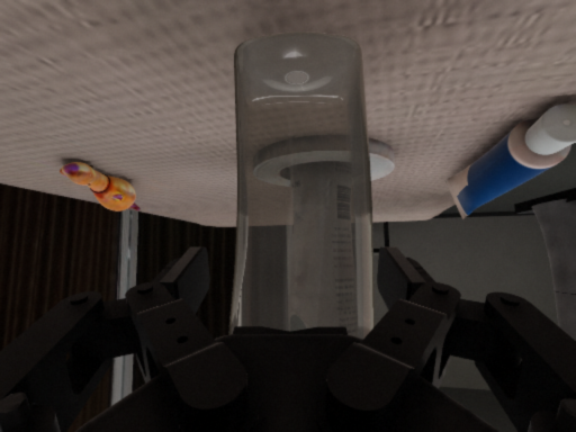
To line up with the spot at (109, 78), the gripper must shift left.
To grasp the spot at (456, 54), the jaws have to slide right.
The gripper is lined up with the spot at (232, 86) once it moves 3cm to the left and 8cm up.
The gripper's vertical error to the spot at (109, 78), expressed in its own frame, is 9cm up.
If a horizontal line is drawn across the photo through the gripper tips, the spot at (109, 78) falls above it.
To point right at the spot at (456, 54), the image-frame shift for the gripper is up.
